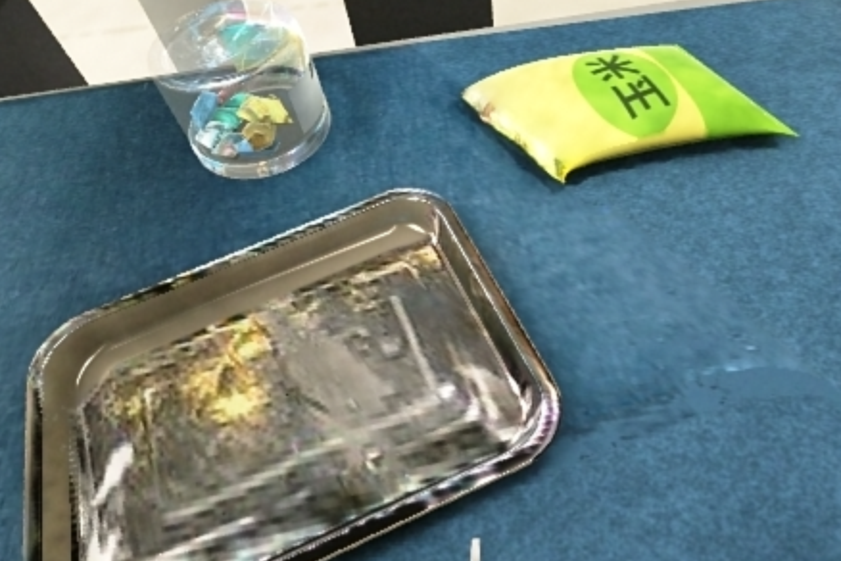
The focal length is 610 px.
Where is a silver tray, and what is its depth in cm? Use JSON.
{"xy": [160, 379], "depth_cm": 34.1}
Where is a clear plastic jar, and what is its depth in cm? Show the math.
Position in the image: (250, 66)
Edges: (202, 5), (278, 157)
Apparent size = √((278 - 202)² + (157 - 5)²) = 170 px
True size ≈ 11.2 cm
Depth = focal length × true size / apparent size = 610 × 11.2 / 170 = 40.2 cm
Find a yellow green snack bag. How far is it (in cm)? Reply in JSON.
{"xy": [663, 93], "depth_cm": 38.6}
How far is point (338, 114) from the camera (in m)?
0.448
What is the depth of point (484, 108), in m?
0.418
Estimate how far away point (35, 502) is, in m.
0.291
